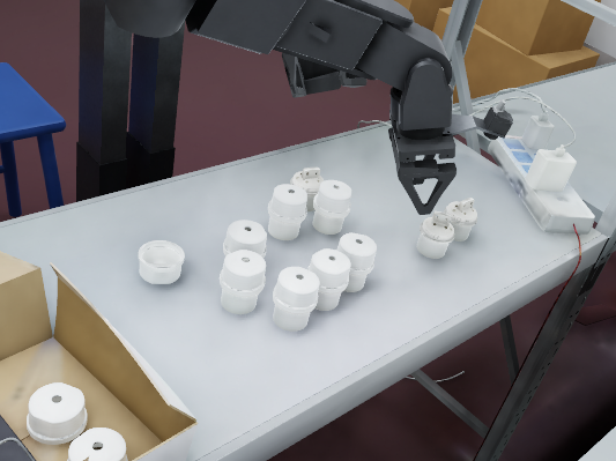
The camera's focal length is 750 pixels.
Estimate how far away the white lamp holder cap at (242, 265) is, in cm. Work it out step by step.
Physical span: about 5.2 cm
Edges: (242, 249), (242, 295)
Span in pixels = 295 - 249 = 46 px
Depth = focal length * physical span / span in pixels = 750 * 5.2 / 46 = 84.8 cm
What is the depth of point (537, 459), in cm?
175.2
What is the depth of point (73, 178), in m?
2.20
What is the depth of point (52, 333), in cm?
76.4
